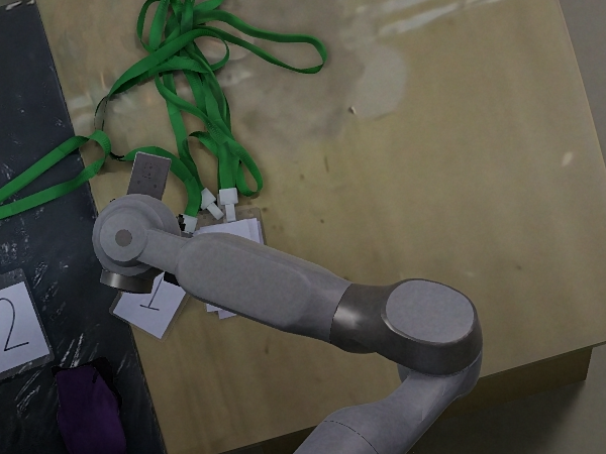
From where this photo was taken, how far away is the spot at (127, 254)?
398 cm

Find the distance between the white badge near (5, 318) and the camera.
439 cm

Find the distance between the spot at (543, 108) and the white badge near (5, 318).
69 cm

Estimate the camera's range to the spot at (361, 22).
445 cm

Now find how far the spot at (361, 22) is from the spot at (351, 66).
5 cm

